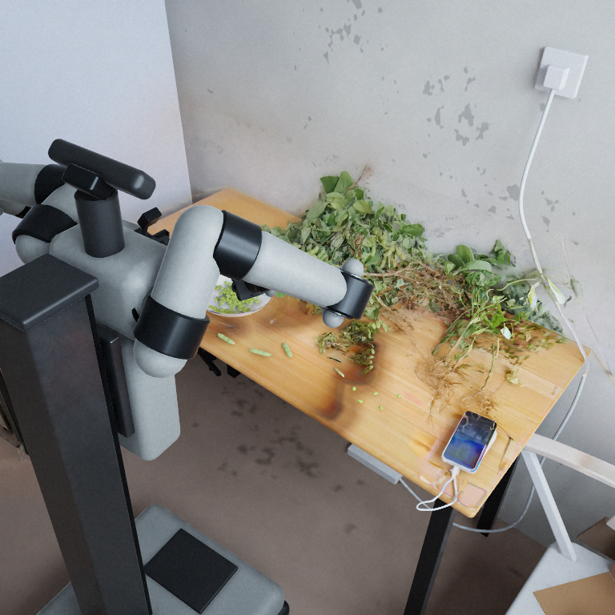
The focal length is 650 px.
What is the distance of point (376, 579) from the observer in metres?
1.866

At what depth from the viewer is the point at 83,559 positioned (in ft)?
3.890

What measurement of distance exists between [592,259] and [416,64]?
0.604 m

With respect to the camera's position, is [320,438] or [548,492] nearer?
[548,492]

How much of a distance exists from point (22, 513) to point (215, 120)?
4.446 ft

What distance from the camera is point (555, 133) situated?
54.40 inches

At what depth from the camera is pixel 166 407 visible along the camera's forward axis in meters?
1.121

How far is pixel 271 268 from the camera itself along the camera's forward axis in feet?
3.041

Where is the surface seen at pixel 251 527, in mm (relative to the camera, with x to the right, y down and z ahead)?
(-173, 674, 1980)

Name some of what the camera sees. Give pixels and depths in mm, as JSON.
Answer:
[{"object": "soybean plants", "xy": [480, 283], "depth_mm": 1501}, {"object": "phone", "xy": [471, 434], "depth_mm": 1288}, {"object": "white round plate", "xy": [265, 299], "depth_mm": 1627}]

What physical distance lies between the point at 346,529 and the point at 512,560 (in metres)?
0.504

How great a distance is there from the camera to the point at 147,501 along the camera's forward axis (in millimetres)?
2034

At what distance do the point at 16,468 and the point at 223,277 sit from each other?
1036 millimetres

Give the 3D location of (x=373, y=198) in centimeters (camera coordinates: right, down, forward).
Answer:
(18.2, -30.1, 177.7)

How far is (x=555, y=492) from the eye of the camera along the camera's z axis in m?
1.849

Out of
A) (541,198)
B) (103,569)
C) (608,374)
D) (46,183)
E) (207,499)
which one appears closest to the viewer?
(46,183)

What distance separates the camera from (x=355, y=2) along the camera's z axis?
5.051 feet

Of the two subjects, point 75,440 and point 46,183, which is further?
point 46,183
